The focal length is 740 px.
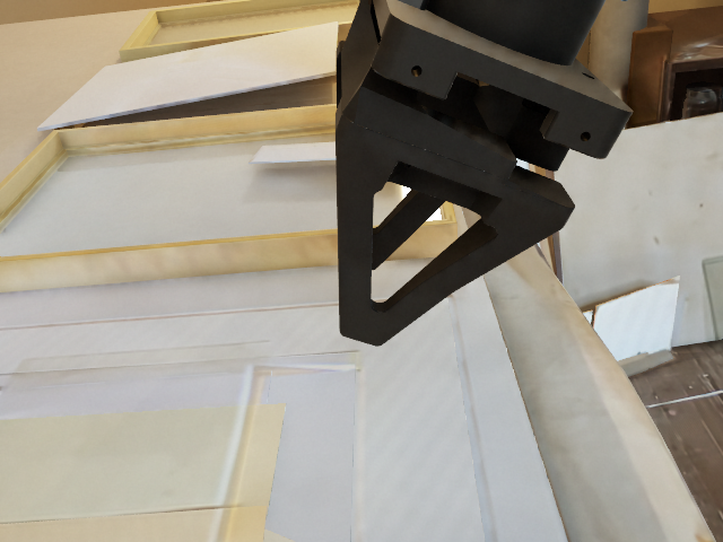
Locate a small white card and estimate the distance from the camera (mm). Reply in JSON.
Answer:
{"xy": [264, 151], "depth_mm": 507}

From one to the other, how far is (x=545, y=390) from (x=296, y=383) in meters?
0.102

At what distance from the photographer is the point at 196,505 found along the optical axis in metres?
0.254

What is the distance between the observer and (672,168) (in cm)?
154.0

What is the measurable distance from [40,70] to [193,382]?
2.191 ft

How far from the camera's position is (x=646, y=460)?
266 millimetres

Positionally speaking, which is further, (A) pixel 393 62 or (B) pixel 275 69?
(B) pixel 275 69

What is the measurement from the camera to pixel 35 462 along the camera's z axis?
0.919ft

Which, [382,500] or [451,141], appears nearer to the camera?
[451,141]

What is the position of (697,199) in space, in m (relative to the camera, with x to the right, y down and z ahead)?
(0.705, -0.151, 1.560)

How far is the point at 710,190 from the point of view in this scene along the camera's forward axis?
1.557 meters

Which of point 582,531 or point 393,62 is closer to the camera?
point 393,62

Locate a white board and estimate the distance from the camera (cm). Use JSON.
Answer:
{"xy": [120, 95], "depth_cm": 66.3}

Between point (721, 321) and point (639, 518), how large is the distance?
61.08 inches

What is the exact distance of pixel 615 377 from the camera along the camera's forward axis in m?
0.305

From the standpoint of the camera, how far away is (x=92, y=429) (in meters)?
0.293

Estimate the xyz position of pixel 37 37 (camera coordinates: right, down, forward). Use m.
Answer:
(-0.436, -0.315, 1.002)

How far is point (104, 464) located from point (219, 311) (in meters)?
0.106

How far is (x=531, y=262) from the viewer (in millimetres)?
388
